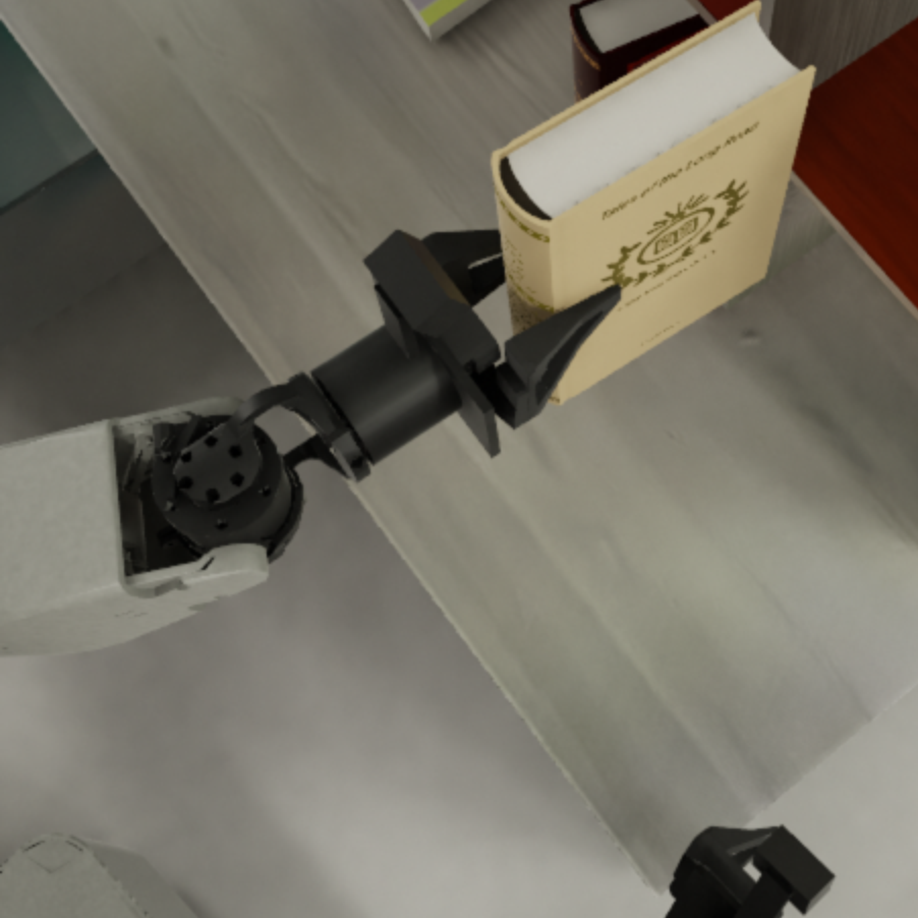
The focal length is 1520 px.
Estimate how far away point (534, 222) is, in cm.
68.1
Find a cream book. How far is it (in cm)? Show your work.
Position in the image: (678, 188)
Opposite edges: (507, 289), (803, 117)
Size in pixels = √((803 − 507)² + (289 − 117)²) = 342 px
Physical size ≈ 17.1 cm
Depth = focal length × physical size ÷ size in pixels = 1520 × 17.1 ÷ 342 = 76.0 cm
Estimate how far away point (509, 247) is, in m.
0.733
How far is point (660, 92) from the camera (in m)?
0.710
